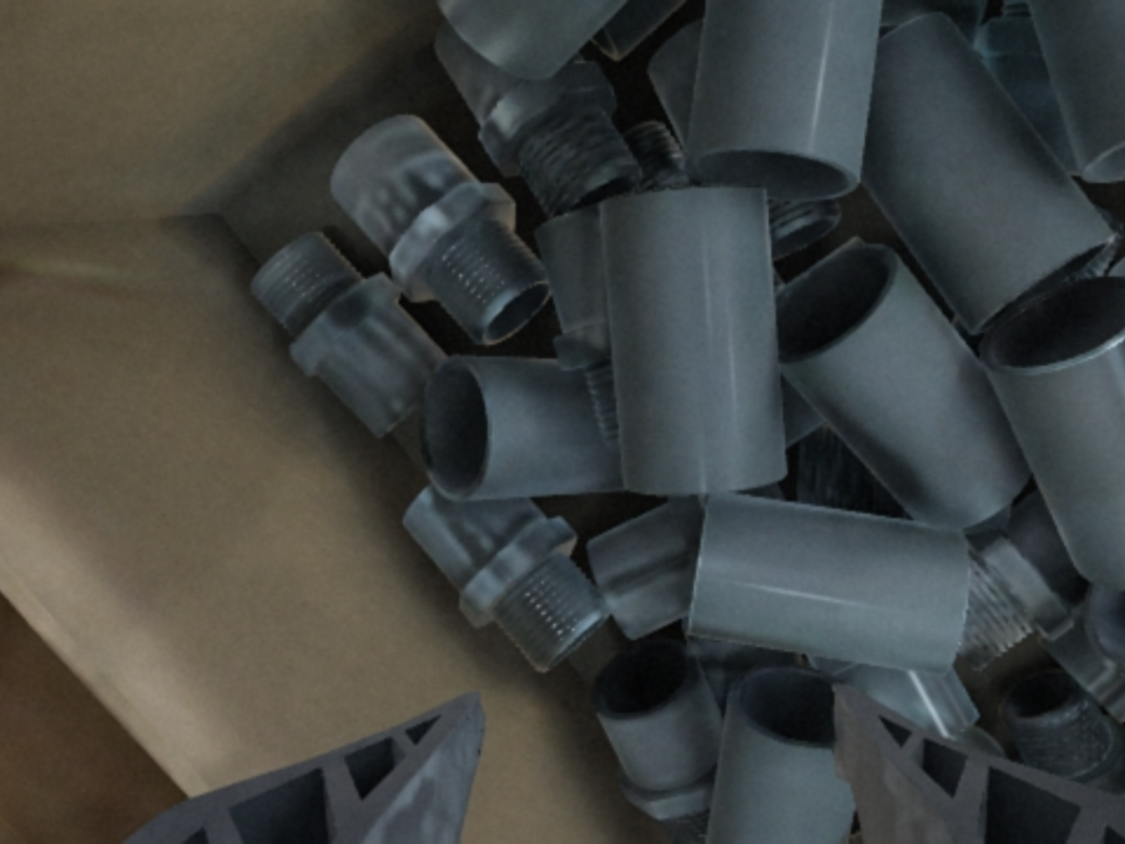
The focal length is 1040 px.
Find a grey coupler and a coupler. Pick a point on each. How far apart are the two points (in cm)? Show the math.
Grey coupler: pixel (856, 570), depth ≈ 18.5 cm
Coupler: pixel (884, 359), depth ≈ 17.0 cm
Offset in the image plane ≈ 3.7 cm
Depth offset = 18.5 - 17.0 = 1.5 cm
Straight-line distance = √(offset in the image plane² + depth offset²) = √(3.7² + 1.5²) = 4.0 cm
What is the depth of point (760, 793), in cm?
19.4
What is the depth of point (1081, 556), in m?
0.185
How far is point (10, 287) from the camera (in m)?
0.167
